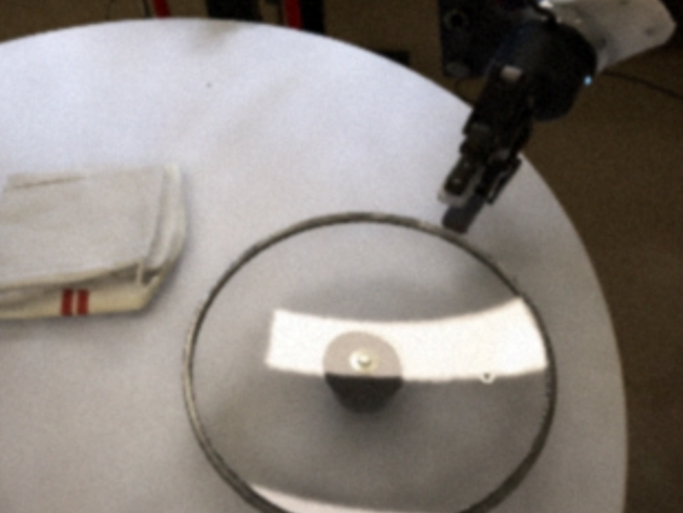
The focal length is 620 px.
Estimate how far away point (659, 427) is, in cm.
116.2
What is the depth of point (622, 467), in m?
0.41
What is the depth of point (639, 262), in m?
1.43
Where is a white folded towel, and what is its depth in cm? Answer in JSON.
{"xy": [74, 246], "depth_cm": 54.1}
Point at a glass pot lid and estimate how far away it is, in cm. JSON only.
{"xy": [372, 423], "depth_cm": 40.4}
